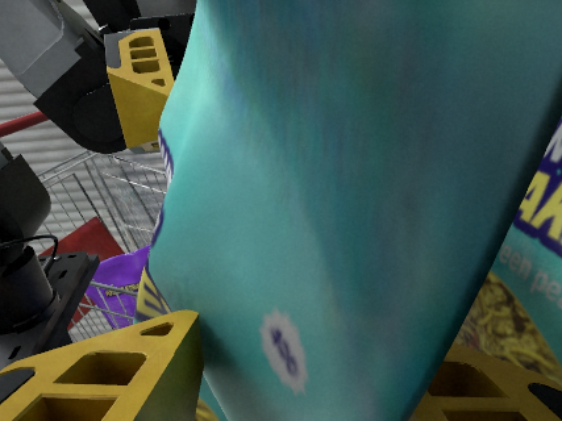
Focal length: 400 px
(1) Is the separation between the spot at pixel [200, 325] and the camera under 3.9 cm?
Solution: No.
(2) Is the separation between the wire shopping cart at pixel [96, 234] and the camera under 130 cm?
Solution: Yes.
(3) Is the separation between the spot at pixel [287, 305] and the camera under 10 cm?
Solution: Yes.
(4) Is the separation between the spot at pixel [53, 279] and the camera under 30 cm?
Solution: No.
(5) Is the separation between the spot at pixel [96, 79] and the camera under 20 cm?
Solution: No.
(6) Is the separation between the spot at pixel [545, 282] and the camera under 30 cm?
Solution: Yes.
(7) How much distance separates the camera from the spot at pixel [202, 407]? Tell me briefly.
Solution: Roughly 15.4 cm.
